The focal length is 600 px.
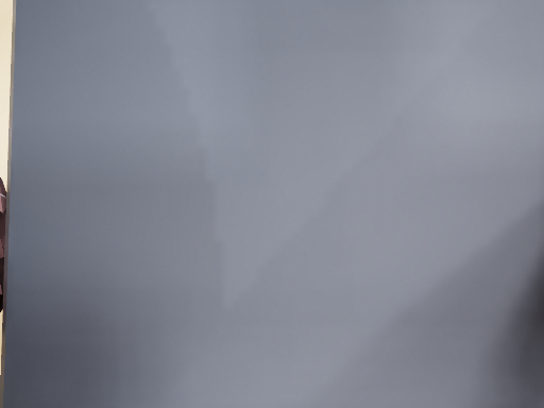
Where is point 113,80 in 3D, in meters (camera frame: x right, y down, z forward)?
(-0.024, -0.019, 0.092)

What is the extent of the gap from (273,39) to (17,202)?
4.6cm

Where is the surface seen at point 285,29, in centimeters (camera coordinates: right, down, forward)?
(0.2, -2.7, 9.2)

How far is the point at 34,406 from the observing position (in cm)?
8.6

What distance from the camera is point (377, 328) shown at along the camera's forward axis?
0.283 feet

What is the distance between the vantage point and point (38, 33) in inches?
3.66

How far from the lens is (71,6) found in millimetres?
93

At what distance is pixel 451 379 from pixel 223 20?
2.50 inches

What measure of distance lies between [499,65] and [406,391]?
0.166 feet

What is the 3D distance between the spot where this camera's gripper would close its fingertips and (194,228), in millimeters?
16

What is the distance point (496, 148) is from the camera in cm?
8.9

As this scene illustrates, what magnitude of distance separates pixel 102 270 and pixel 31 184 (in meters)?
0.017

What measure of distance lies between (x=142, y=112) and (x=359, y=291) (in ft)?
0.139

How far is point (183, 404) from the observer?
8.6cm

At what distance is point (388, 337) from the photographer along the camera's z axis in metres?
0.086

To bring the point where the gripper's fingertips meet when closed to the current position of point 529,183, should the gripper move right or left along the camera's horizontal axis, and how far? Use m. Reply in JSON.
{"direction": "right", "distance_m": 0.035}

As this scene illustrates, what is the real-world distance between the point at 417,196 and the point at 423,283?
0.042 ft

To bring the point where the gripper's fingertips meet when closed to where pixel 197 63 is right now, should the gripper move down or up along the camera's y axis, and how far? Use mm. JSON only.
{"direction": "up", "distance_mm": 25}

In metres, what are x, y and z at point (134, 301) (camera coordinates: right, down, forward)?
(-0.020, 0.014, 0.088)

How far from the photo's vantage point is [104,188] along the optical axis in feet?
0.294

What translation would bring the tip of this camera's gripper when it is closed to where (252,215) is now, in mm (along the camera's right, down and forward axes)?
(-6, -2, -6)

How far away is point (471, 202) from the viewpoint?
8.8 centimetres
